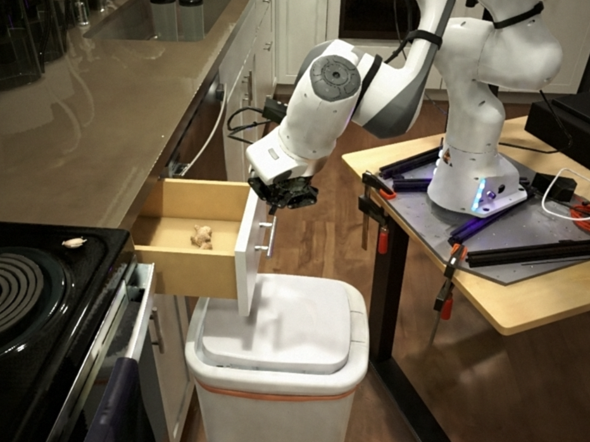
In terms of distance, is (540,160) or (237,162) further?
(237,162)

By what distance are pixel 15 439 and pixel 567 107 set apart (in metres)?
1.51

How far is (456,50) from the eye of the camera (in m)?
1.04

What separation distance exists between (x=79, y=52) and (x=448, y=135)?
113.8cm

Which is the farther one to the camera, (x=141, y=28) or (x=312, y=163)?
(x=141, y=28)

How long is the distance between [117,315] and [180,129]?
1.769 feet

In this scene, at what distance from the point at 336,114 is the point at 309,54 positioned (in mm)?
131

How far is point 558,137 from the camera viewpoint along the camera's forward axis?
4.928 feet

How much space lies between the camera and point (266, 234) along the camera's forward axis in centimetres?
238.4

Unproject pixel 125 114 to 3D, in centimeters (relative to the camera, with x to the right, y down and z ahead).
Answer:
(-40.5, -25.5, 126.0)

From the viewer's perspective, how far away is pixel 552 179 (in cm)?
130.4

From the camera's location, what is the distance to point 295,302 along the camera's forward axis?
47.43 inches

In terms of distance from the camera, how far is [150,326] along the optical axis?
1130 mm

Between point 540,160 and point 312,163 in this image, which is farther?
point 540,160

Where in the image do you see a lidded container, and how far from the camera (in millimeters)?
(190, 11), 2026 millimeters

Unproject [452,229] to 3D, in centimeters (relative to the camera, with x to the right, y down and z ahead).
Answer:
(34.9, 2.0, 120.1)

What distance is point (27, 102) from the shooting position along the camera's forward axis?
4.287 ft

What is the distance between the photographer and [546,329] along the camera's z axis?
196.0 cm
